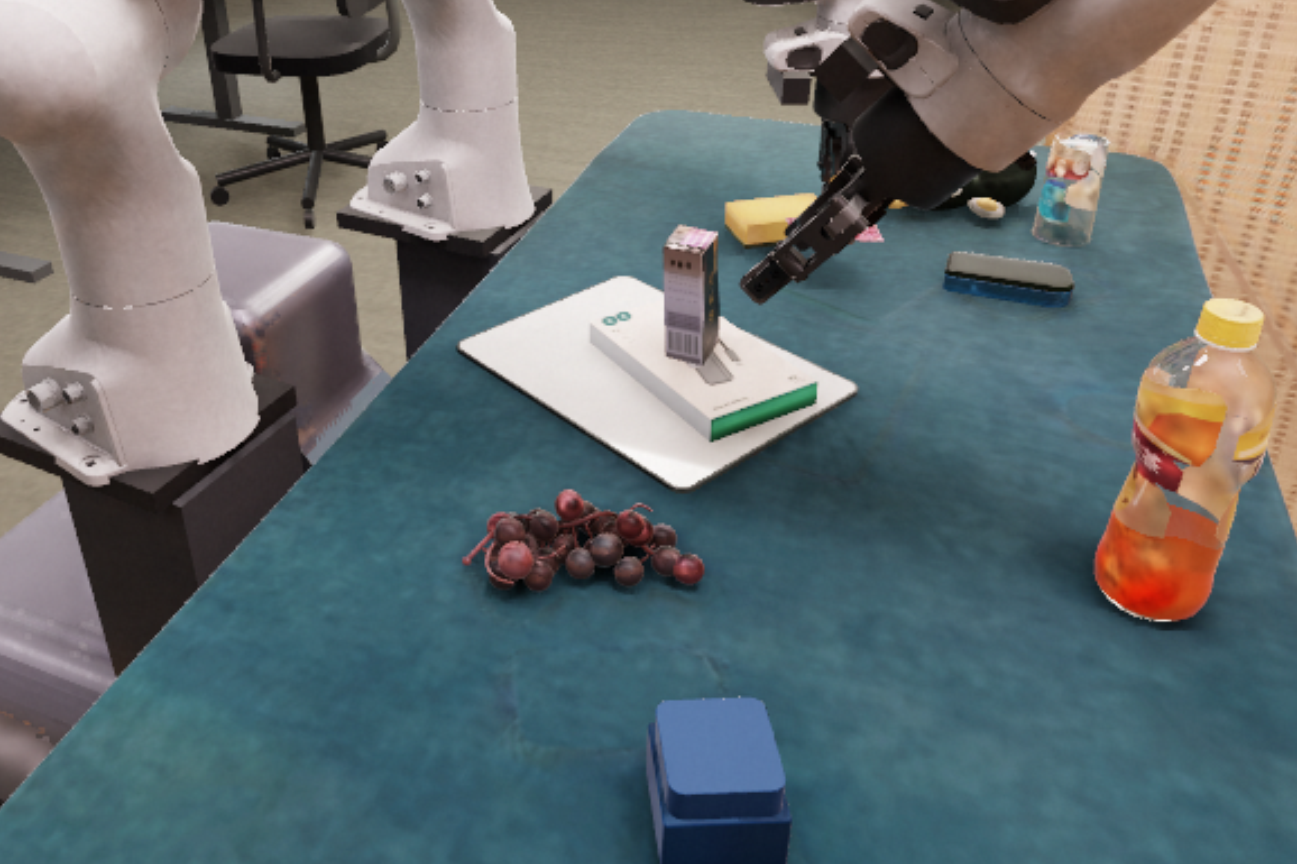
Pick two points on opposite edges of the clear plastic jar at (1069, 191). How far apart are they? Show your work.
Physical span ≈ 12.5 cm
Endpoints: (1059, 246), (1082, 132)
Apparent span = √((1082 − 1059)² + (246 − 132)²) = 116 px
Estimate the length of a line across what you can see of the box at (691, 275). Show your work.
Physical span ≈ 11.8 cm
Endpoints: (690, 227), (693, 363)
Apparent span = √((693 − 690)² + (363 − 227)²) = 136 px
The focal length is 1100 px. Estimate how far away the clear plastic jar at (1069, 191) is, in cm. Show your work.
Depth = focal length × physical span / apparent span = 1100 × 12.5 / 116 = 118.5 cm
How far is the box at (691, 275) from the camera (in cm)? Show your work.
Depth = focal length × physical span / apparent span = 1100 × 11.8 / 136 = 95.4 cm
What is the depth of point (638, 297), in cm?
112.0
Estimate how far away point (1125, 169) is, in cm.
139.4
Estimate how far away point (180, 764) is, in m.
0.638
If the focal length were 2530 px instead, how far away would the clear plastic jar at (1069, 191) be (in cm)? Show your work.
Depth = focal length × physical span / apparent span = 2530 × 12.5 / 116 = 272.6 cm
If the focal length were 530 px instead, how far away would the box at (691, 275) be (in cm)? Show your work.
Depth = focal length × physical span / apparent span = 530 × 11.8 / 136 = 46.0 cm
